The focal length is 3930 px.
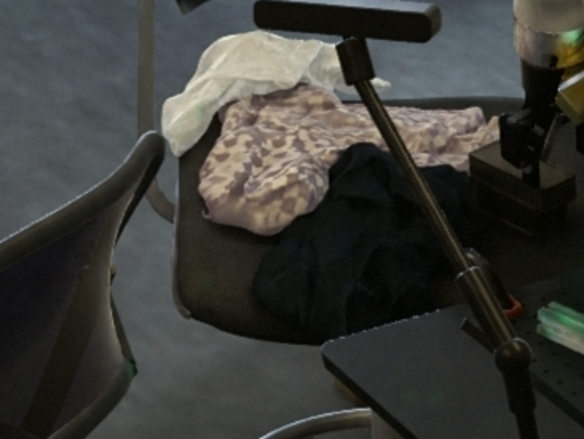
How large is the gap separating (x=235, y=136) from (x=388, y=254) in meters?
0.29

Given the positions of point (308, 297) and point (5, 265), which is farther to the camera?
point (308, 297)

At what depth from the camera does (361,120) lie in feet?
14.42

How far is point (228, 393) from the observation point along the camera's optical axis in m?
5.42

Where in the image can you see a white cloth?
(248, 63)

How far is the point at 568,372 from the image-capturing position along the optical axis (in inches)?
153.81

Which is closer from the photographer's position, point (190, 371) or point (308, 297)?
point (308, 297)

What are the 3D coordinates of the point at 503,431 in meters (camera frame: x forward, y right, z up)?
(3.831, 0.206, -0.207)

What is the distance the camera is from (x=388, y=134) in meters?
3.64

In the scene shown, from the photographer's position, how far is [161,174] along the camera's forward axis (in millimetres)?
5992

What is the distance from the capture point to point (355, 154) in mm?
4260

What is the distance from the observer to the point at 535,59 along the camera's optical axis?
4074 millimetres

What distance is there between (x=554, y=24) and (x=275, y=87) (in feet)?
1.64

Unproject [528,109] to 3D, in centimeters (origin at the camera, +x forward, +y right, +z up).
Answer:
(413.7, 25.0, 11.6)

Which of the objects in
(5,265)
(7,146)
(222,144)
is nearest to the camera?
(5,265)

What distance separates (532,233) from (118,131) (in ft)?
6.40

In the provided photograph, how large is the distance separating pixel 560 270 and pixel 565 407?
1.193 ft

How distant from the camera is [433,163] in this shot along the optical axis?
170.47 inches
